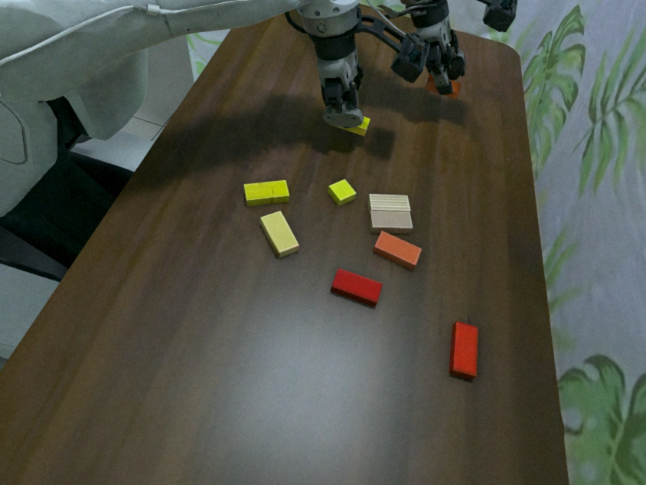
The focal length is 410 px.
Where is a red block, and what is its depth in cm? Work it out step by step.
Pixel: (468, 368)
Endpoints: (462, 377), (466, 324)
Size in pixels = sqrt((466 - 462)^2 + (377 - 324)^2) = 53 px
True size: about 6.3 cm
Distance = focal length * true size / size in pixels = 410 * 6.3 / 53 = 48.7 cm
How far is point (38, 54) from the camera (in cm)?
33.9
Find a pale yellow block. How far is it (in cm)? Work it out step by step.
Pixel: (275, 227)
Endpoints: (270, 214), (289, 253)
Size in pixels = sqrt((289 - 270)^2 + (253 - 214)^2) = 43 px
True size: about 6.1 cm
Distance = focal length * true size / size in pixels = 410 * 6.1 / 43 = 58.2 cm
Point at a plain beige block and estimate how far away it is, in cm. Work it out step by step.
Pixel: (396, 222)
Endpoints: (368, 221), (411, 222)
Size in pixels = sqrt((411 - 368)^2 + (222 - 221)^2) = 43 px
True size: about 6.1 cm
Distance = focal length * true size / size in pixels = 410 * 6.1 / 43 = 58.2 cm
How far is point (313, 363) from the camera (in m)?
0.47
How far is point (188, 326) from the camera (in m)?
0.47
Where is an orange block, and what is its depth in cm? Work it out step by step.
Pixel: (407, 256)
Endpoints: (376, 241), (417, 259)
Size in pixels = sqrt((417 - 376)^2 + (259 - 241)^2) = 45 px
True size: about 6.1 cm
Distance = focal length * true size / size in pixels = 410 * 6.1 / 45 = 55.6 cm
